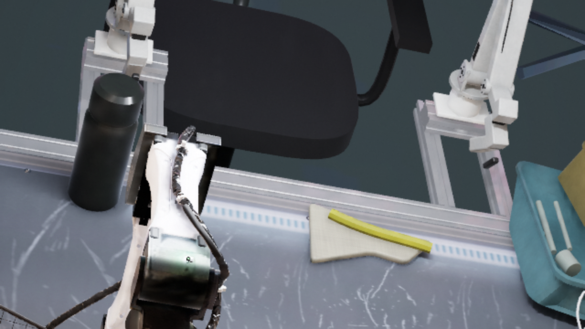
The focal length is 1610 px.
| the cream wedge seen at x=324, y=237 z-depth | 2.5 m. |
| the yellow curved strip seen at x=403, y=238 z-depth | 2.5 m. |
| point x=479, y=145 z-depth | 2.7 m. |
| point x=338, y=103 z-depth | 3.4 m. |
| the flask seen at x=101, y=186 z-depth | 2.4 m. |
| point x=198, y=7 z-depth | 3.5 m. |
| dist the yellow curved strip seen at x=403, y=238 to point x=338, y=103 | 0.9 m. |
